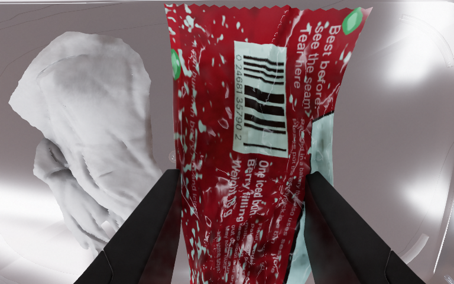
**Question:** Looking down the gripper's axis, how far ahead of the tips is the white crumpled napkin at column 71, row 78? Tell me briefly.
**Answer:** Roughly 34 millimetres.

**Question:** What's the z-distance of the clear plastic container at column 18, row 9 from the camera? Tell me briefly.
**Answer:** Approximately 160 millimetres.

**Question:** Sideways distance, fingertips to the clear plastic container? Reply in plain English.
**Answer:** 101 millimetres left to line up with the clear plastic container.

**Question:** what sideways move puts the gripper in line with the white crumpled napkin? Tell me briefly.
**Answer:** Something like 59 millimetres left.

